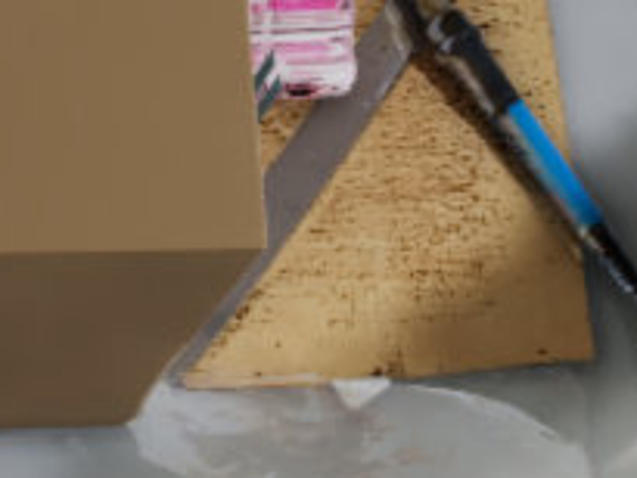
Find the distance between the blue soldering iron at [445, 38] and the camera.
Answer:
That's 2.08 meters.
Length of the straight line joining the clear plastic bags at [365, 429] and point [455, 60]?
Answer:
~0.19 meters
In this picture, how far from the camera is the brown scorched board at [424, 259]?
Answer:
It's roughly 2.06 meters from the lens.
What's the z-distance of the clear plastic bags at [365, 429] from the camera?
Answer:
The camera is 2.01 meters from the clear plastic bags at [365, 429].
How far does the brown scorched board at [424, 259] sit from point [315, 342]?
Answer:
Estimated: 0.07 meters.
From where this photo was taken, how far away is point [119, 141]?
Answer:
I'd say 1.76 meters.
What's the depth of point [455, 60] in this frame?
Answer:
Looks like 2.08 meters.
